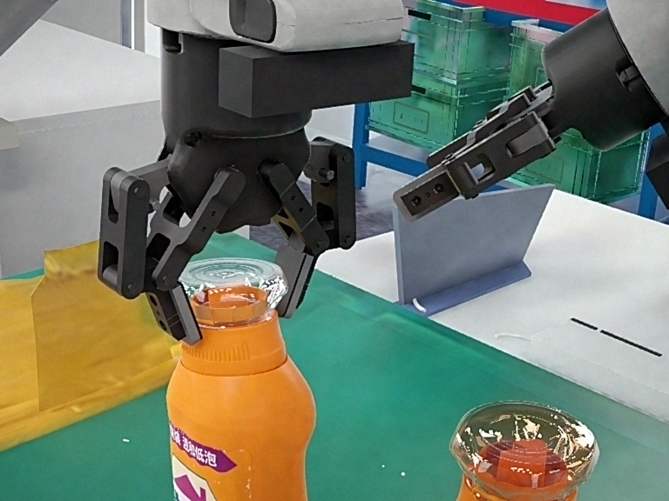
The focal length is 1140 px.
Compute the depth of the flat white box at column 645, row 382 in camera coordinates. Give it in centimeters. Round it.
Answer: 115cm
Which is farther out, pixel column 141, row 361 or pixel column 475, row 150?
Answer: Pixel column 141, row 361
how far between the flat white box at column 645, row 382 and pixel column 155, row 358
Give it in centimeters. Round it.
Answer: 49cm
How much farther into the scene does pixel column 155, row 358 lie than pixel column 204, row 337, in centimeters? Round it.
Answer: 55cm
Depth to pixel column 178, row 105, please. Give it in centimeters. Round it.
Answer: 54cm
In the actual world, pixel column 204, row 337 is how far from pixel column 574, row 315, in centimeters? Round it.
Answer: 86cm
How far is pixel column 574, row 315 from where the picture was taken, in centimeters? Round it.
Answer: 137cm
